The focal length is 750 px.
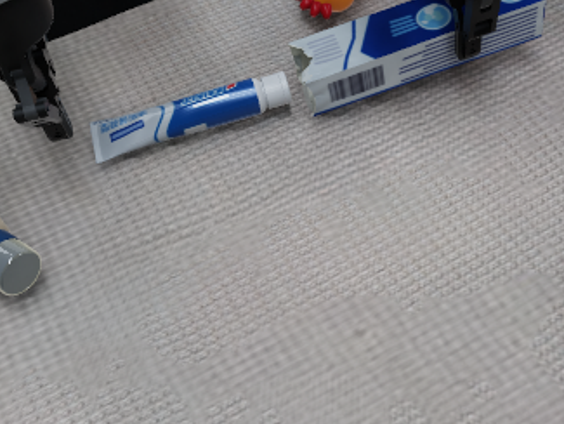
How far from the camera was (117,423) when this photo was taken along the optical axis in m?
0.553

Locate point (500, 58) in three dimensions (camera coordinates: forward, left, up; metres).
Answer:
(0.736, -0.214, 0.149)

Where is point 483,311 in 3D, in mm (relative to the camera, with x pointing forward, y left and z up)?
(584, -159, -79)

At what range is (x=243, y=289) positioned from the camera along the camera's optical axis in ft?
1.998

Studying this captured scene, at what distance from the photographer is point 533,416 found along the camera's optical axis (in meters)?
0.532

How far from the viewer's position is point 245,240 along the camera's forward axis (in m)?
0.637

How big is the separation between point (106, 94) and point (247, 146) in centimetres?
15.6

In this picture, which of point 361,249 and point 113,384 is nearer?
point 113,384

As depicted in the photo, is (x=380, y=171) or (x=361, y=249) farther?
(x=380, y=171)

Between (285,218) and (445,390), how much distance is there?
7.85 inches

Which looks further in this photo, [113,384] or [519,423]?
[113,384]

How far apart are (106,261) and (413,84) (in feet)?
1.086

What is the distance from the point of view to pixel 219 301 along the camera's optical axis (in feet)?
1.984

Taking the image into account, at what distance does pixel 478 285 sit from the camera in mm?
596

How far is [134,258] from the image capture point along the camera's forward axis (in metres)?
0.634

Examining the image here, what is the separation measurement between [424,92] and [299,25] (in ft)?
0.506

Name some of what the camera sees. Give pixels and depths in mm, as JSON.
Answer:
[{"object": "blue white box", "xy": [321, 68], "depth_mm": 671}, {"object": "toothpaste tube", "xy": [110, 139], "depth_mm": 691}]

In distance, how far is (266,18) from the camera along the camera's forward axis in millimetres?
789
